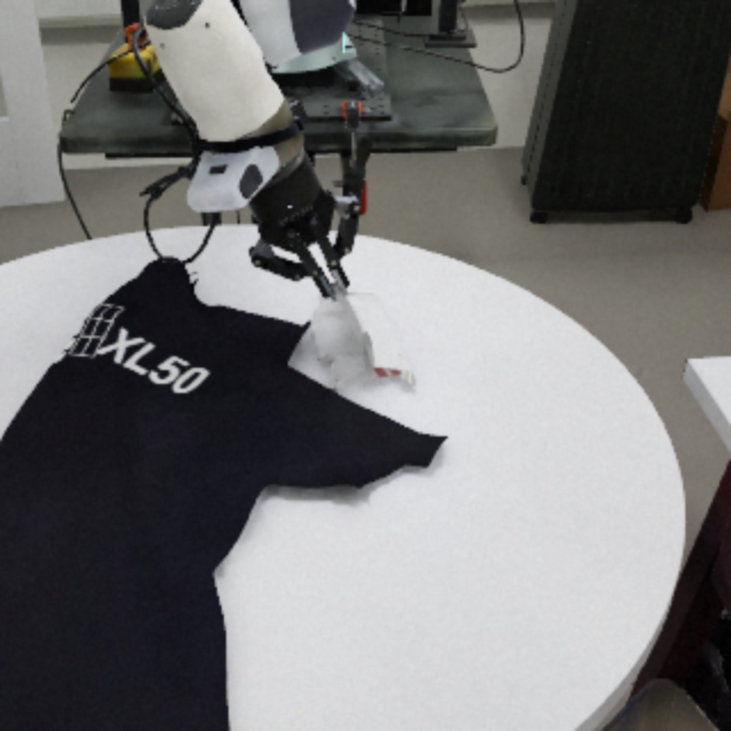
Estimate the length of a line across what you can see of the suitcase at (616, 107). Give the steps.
Actual span ≈ 49.4 cm
Endpoints: (537, 90), (714, 128)
Span in the image = √((714 - 537)² + (128 - 90)²) = 181 px
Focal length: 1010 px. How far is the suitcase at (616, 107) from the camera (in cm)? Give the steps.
Depth = focal length · actual span / span in the image = 1010 · 49.4 / 181 = 275.7 cm
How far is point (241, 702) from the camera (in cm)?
73.7
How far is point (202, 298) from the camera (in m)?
1.23
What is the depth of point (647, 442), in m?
0.96
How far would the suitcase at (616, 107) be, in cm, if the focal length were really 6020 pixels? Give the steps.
Depth = focal length · actual span / span in the image = 6020 · 49.4 / 181 = 1643.0 cm
